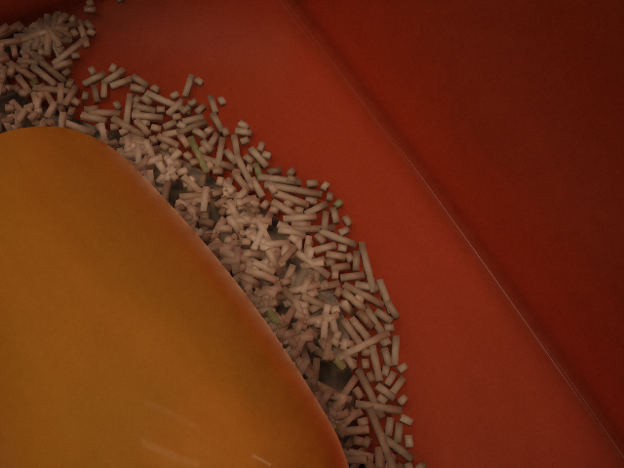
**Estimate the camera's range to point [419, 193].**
194 mm

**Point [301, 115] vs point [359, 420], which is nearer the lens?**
point [359, 420]

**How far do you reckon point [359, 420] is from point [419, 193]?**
59 mm

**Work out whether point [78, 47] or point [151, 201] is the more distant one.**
point [78, 47]

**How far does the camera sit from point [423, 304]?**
181 mm

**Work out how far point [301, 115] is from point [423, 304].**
58 mm

